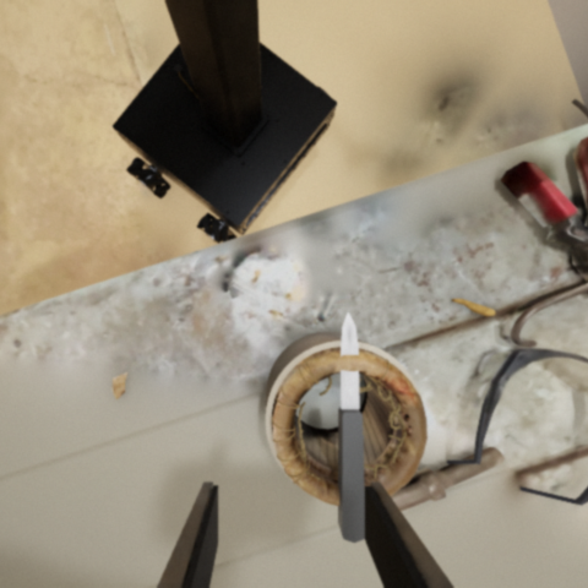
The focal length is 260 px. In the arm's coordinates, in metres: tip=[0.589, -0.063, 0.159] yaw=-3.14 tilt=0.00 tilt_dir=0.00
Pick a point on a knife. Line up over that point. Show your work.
Knife: at (349, 477)
Going straight down, the gripper lands at: (280, 408)
Gap right in the picture ≈ 0.054 m
Gap up in the picture ≈ -0.049 m
Picture right, in the arm's axes = (cos(yaw), sin(yaw)) = (cos(-3.14), sin(-3.14)) = (-1.000, -0.002)
Picture up, in the arm's axes = (-sin(yaw), cos(yaw)) = (0.002, -1.000)
Move = gap right × picture right + gap up × picture up = 0.054 × (-1.000, -0.002) + (-0.049) × (0.002, -1.000) = (-0.054, 0.049) m
Target = tip + move = (0.589, -0.063) + (-0.054, 0.049) = (0.535, -0.014) m
Length of the move = √((-0.054)² + 0.049²) = 0.073 m
Already lined up (within 0.02 m)? 0.073 ≥ 0.02, so no
